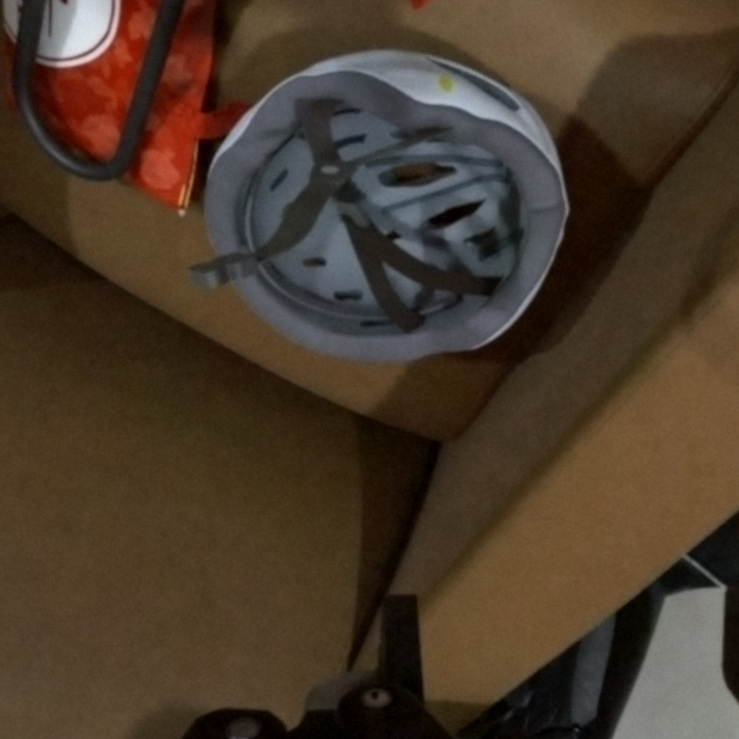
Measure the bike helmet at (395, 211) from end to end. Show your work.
True span ≈ 21.7 cm
Opposite edges: (232, 130), (540, 284)
Apparent span = √((540 − 232)² + (284 − 130)²) = 344 px
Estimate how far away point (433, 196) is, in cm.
57.8
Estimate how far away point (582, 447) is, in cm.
43.3
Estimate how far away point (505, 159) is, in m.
0.464
